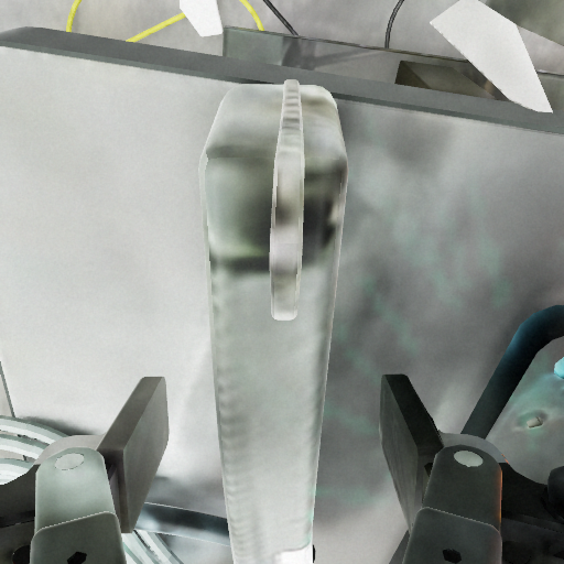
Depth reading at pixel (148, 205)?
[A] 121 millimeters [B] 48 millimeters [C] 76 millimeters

A

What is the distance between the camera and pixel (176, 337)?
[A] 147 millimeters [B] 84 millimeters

A

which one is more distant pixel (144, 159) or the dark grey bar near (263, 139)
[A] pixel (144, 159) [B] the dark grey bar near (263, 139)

A

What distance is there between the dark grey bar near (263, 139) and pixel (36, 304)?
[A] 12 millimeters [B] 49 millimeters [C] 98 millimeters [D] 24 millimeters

C

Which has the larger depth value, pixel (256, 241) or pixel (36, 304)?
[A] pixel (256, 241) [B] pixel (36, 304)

B

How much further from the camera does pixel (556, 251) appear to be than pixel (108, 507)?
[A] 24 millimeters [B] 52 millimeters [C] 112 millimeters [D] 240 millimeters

B

